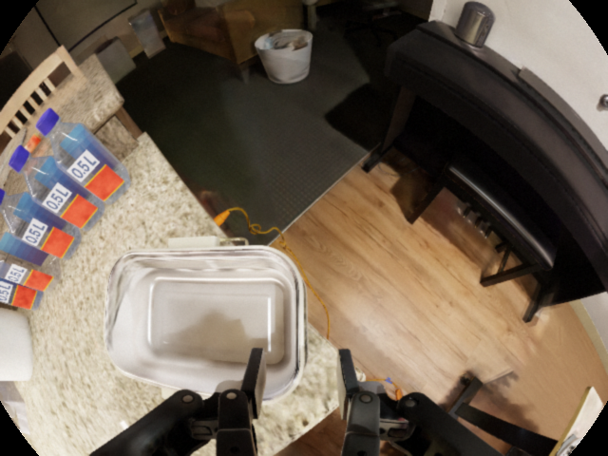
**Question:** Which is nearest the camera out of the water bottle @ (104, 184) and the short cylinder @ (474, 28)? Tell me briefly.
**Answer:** It looks like the water bottle is nearer.

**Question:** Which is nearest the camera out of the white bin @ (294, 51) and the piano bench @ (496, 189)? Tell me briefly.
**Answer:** It looks like the piano bench is nearer.

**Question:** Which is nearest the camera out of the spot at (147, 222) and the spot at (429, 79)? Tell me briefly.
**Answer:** It looks like the spot at (147, 222) is nearer.

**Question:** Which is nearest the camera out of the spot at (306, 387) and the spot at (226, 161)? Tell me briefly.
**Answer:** It looks like the spot at (306, 387) is nearer.

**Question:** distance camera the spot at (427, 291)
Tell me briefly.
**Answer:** About 102.5cm from the camera.

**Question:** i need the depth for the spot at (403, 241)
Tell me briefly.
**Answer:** The camera is 112.4cm from the spot at (403, 241).

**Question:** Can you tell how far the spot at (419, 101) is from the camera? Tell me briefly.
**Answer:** It's roughly 101.5cm from the lens.

